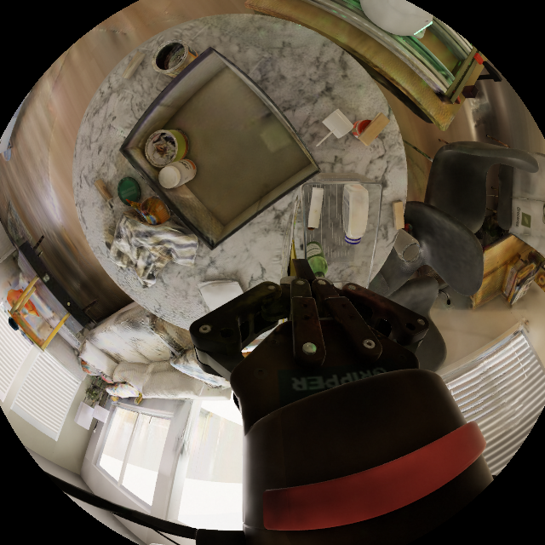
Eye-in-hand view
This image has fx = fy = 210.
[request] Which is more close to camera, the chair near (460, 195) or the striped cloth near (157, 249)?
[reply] The striped cloth.
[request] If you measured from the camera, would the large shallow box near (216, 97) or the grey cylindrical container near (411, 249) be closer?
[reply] The large shallow box.
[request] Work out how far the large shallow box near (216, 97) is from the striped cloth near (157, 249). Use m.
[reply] About 0.420 m.
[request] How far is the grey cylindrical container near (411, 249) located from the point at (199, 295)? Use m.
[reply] About 0.864 m.
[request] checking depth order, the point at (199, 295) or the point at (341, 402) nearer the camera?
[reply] The point at (341, 402).
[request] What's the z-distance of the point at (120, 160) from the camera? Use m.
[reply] About 0.403 m.
